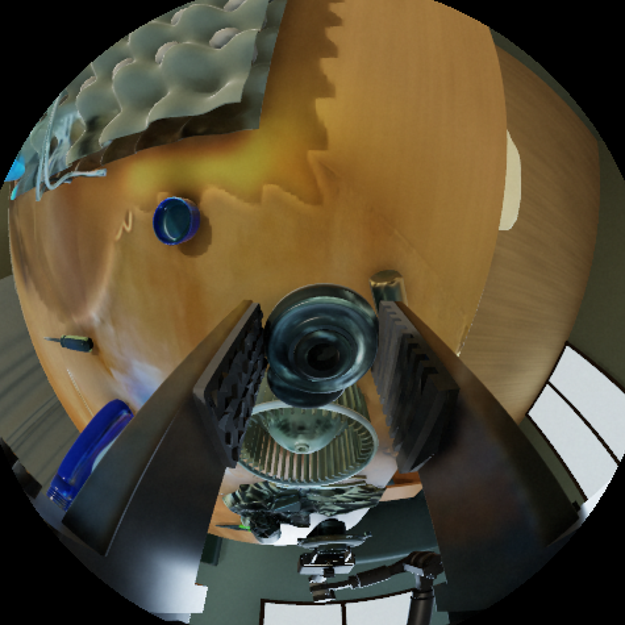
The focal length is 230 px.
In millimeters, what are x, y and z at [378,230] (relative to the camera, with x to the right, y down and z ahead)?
(55, -68, 182)

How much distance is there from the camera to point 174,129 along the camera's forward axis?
13.1 cm

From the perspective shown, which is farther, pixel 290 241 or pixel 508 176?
pixel 508 176

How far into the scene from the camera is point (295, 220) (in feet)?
0.589

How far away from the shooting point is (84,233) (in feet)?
0.563

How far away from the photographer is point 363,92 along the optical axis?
133mm

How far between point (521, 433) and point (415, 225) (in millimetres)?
194

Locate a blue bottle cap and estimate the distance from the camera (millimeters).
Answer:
[174,224], 165 millimeters

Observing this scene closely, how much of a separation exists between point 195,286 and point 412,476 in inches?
62.35

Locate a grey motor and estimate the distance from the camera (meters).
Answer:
(270, 525), 0.329 meters

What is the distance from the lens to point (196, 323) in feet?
0.703

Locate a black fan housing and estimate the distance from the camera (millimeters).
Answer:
(332, 544), 340 millimeters

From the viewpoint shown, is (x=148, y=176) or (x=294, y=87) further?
(x=148, y=176)

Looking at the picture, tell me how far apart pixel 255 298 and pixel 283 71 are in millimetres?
214

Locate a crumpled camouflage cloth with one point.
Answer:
[263, 495]

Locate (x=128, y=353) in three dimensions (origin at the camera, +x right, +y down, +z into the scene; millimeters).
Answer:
(-237, 51, 231)

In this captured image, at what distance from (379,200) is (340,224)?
39 mm

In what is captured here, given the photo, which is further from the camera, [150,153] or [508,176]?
[508,176]

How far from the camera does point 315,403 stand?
2.87 inches

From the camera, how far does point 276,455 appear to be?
0.813ft

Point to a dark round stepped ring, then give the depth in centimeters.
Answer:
(303, 366), 6.2 centimeters

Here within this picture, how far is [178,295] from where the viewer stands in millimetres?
203
